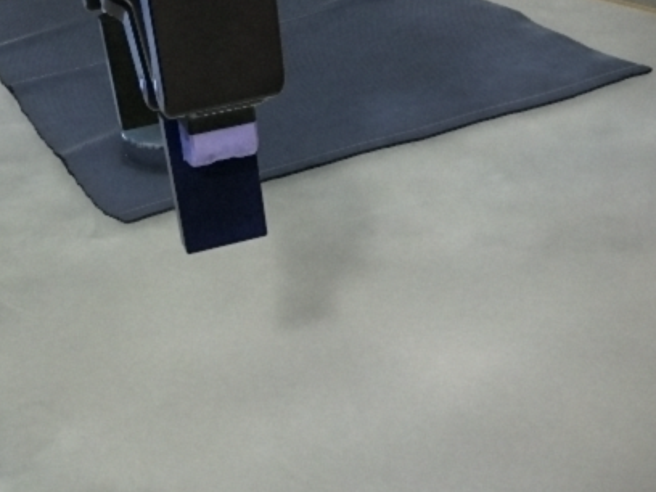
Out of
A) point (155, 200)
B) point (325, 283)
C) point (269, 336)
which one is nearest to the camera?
point (269, 336)

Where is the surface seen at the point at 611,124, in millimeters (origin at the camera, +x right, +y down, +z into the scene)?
(152, -65, 591)

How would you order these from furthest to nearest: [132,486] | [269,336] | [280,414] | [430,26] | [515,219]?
[430,26]
[515,219]
[269,336]
[280,414]
[132,486]

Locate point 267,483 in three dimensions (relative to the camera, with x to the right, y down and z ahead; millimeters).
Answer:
(-20, 80, 366)

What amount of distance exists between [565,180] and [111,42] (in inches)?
11.01

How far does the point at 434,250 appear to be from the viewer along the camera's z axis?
1.610ft

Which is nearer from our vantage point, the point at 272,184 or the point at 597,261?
the point at 597,261

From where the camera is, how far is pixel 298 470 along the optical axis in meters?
0.371

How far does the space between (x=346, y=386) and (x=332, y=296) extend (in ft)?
0.205

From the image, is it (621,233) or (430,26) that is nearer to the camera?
(621,233)

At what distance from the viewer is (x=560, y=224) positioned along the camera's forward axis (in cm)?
50.4

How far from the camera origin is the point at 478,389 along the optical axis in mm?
403

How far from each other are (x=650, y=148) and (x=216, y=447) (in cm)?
29.8

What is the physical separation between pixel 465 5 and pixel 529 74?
5.34 inches

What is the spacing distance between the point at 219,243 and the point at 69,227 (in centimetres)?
27.4

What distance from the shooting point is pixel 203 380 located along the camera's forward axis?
0.417 meters

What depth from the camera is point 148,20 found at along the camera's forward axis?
0.220 metres

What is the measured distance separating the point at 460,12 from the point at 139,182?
30.1 cm

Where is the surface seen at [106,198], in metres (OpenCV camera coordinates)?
(-0.113, -0.024, 0.549)

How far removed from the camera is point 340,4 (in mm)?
782

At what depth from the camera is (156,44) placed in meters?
0.221

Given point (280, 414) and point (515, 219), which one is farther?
point (515, 219)

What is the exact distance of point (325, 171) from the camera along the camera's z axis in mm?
565
